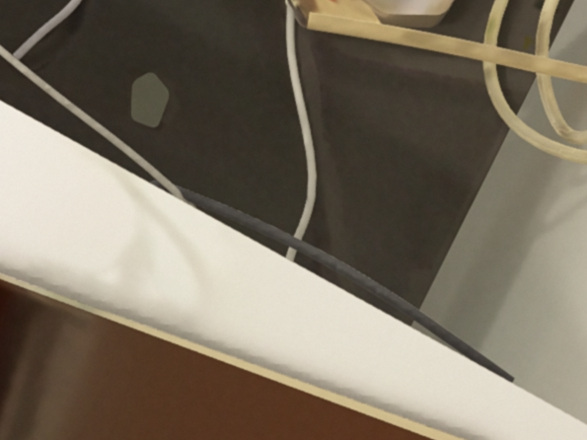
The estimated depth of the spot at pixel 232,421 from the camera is 440 mm.
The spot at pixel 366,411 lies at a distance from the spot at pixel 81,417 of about 107 mm.
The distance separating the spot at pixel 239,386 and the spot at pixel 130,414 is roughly 42 mm.
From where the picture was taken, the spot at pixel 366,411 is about 447 mm away.
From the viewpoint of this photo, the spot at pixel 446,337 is 496 mm away.
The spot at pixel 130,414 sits 436 mm from the camera.
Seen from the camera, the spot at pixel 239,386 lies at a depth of 442 mm.
